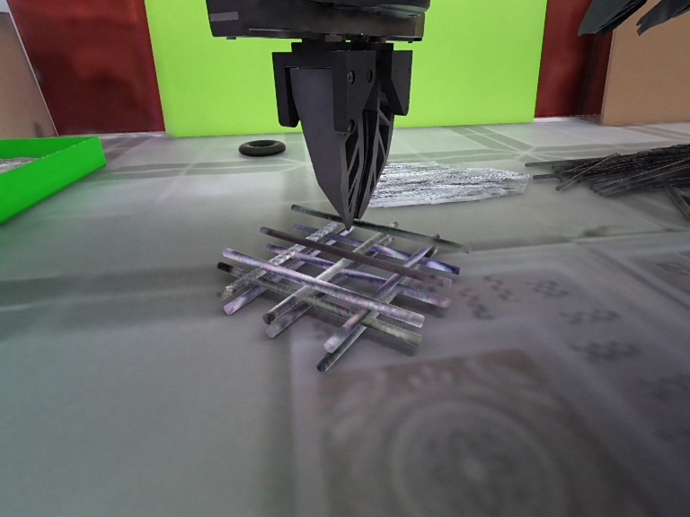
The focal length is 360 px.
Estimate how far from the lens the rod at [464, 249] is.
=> 7.2 in
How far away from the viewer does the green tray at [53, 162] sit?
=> 13.1 in
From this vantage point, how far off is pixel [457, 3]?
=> 22.3 in
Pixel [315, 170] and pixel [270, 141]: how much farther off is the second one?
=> 11.4 in
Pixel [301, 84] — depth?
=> 6.4 in
